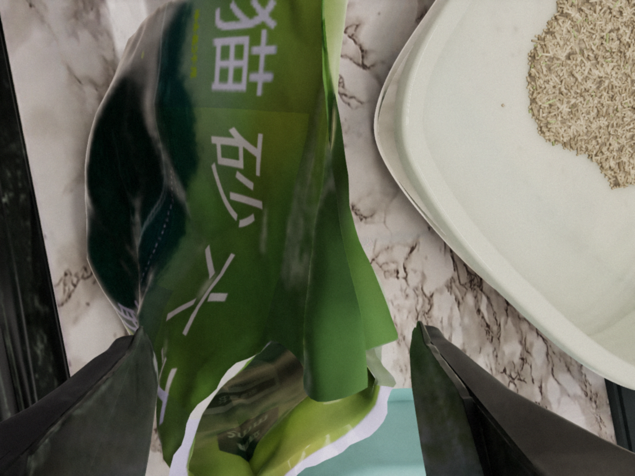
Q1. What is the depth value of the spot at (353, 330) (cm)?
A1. 16.8cm.

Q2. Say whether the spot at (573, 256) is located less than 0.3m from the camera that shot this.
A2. No.

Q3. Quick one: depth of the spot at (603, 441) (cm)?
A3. 8.4cm.

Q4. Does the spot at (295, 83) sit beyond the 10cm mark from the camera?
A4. Yes.

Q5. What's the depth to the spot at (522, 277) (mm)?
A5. 428mm.

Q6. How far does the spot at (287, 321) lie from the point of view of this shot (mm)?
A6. 219mm.

